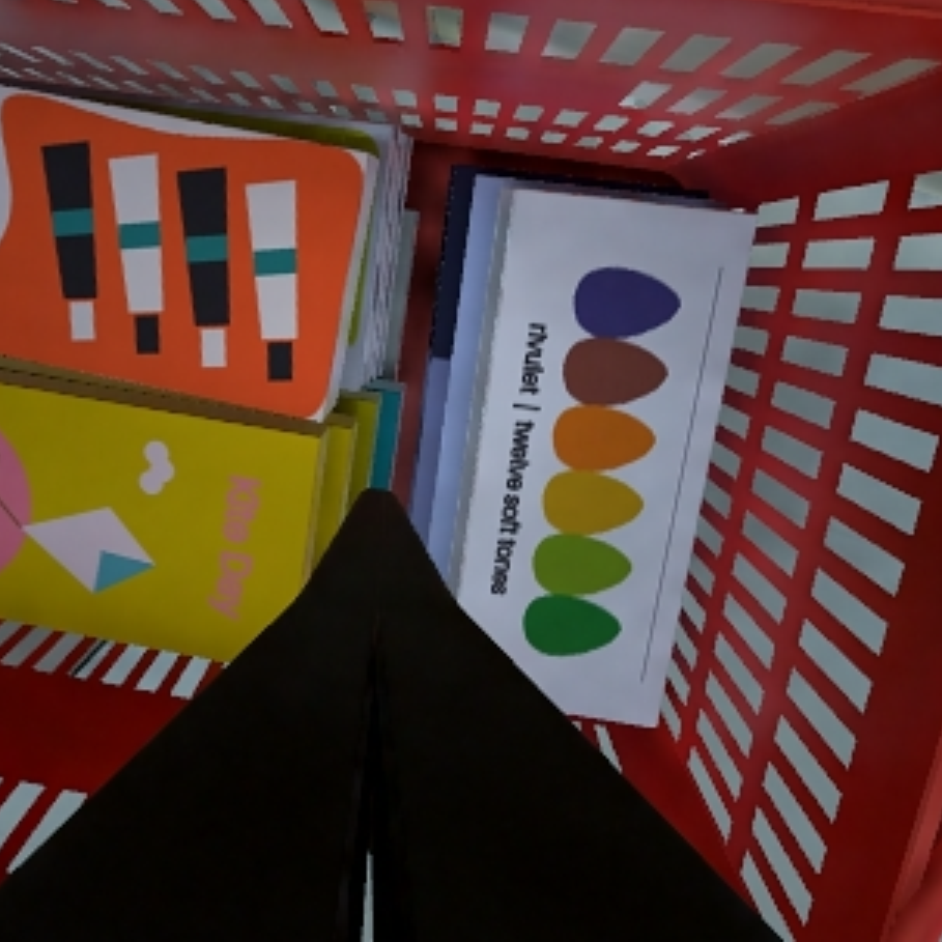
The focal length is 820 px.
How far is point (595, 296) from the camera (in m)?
0.313
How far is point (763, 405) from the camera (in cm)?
31.2
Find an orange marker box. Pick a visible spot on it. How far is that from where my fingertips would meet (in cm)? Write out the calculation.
Where the fingertips would meet: at (376, 524), depth ≈ 11.6 cm
Orange marker box: at (206, 209), depth ≈ 33.4 cm
Ahead = object depth − fingertip depth = 33.4 − 11.6 = 21.8 cm
Right of the fingertips ≈ -7.1 cm
Down from the fingertips ≈ -9.0 cm
Distance = √(ahead² + right² + down²) = √(21.8² + (-7.1)² + (-9.0)²) = 24.6 cm
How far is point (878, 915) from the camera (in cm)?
21.8
